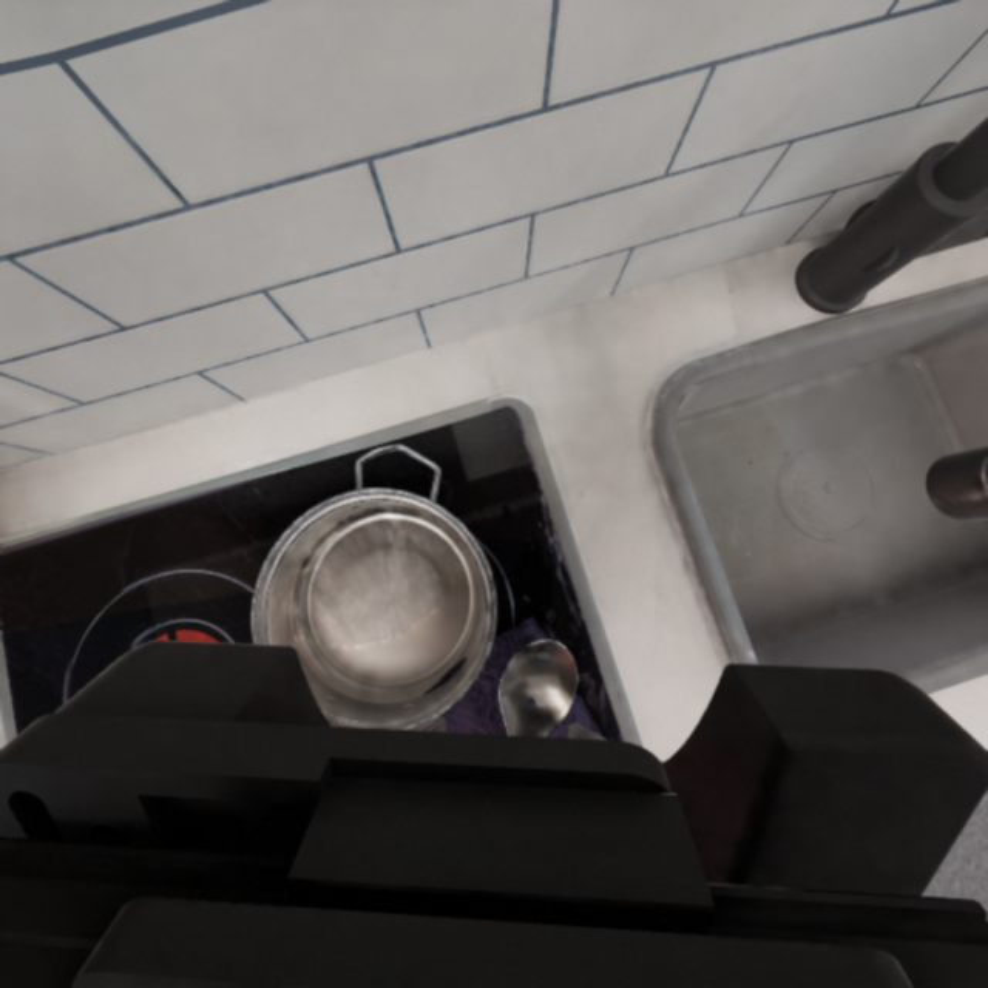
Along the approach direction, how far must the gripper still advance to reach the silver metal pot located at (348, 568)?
6.9 cm
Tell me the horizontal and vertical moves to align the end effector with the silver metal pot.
left 7.7 cm, then up 1.9 cm
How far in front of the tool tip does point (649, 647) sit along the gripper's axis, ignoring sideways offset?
6.3 cm
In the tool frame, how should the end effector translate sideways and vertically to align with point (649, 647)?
right 6.7 cm, then down 1.6 cm
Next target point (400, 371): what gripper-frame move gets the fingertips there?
left 5.9 cm, then up 10.4 cm, then forward 12.4 cm
